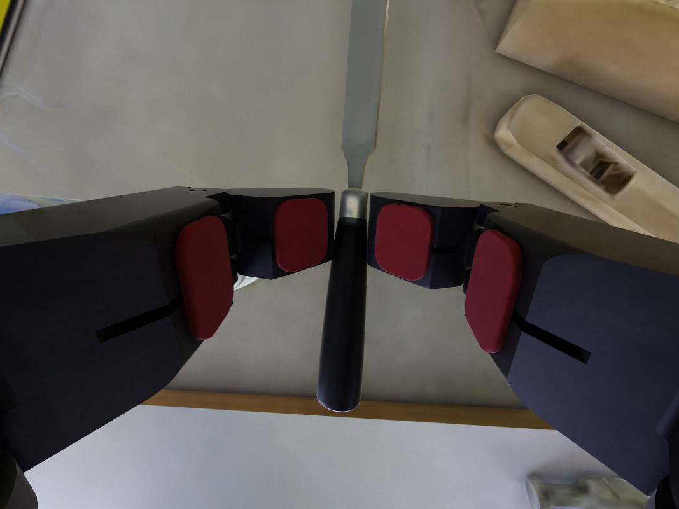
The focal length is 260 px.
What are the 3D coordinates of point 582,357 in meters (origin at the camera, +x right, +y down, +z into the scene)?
(0.050, 0.021, 0.050)

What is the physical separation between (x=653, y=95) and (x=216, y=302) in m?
0.296

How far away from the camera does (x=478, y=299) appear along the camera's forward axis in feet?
0.260

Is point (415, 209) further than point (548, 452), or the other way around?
point (548, 452)

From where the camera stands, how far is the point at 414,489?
21.6 centimetres

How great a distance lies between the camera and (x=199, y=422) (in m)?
0.242

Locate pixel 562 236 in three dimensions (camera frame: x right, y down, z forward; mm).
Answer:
(53, -4, 57)

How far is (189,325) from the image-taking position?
7.3 centimetres

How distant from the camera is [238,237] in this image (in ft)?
0.392

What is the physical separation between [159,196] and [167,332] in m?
0.051

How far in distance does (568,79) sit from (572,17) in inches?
2.10

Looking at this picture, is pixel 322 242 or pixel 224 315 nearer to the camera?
pixel 224 315

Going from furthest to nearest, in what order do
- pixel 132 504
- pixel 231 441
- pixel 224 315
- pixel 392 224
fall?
pixel 132 504
pixel 231 441
pixel 392 224
pixel 224 315

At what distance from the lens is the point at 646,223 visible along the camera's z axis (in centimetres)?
16.6

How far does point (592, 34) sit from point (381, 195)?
0.169 meters

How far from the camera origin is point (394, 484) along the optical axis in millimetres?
219

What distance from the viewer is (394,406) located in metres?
0.227
